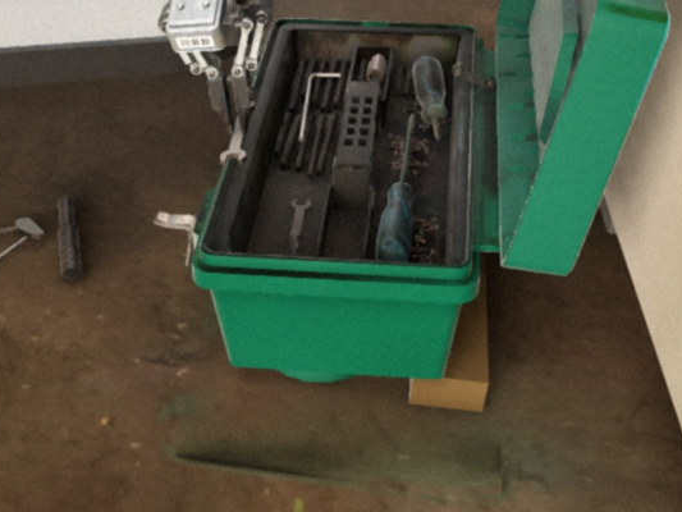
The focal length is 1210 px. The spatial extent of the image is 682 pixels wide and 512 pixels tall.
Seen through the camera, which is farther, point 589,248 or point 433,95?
point 589,248

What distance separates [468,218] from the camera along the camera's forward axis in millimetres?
1009

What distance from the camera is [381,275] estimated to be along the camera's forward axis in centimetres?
96.1

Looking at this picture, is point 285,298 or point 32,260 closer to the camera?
point 285,298

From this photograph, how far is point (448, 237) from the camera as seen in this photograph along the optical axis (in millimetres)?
1044

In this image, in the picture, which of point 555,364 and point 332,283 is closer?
point 332,283

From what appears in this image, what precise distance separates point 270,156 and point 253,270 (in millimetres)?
235

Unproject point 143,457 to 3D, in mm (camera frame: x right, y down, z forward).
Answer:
(-160, 164, 985)

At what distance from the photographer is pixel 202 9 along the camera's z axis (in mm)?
903

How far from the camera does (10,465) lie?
962 millimetres

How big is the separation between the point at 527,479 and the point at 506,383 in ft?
0.413

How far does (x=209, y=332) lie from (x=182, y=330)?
2.5 centimetres

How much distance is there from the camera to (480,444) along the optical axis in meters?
1.040

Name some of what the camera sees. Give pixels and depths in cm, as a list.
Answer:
- long blue-grey screwdriver (389, 236): 100.4 cm
- grey spanner (297, 216): 109.0 cm
- short blue-grey screwdriver (425, 92): 121.7 cm
- green toolbox (543, 133): 105.3 cm
- silver spanner (234, 144): 102.2 cm

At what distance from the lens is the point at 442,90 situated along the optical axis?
4.014 ft

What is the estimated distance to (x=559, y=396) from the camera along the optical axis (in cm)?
110.4

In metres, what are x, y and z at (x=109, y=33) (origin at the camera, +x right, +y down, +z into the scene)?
(-0.262, -0.251, 1.369)

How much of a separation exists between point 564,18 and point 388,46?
31.4 cm
